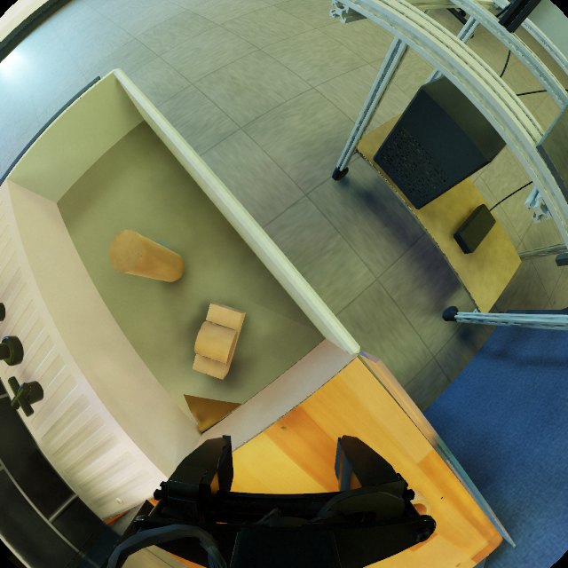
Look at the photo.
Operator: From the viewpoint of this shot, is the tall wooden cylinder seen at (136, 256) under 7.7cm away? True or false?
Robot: false
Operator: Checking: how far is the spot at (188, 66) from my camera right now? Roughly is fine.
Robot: about 74cm
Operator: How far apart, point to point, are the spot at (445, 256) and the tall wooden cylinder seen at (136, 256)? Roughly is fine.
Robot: about 62cm
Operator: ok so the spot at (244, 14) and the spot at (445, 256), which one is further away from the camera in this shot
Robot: the spot at (244, 14)
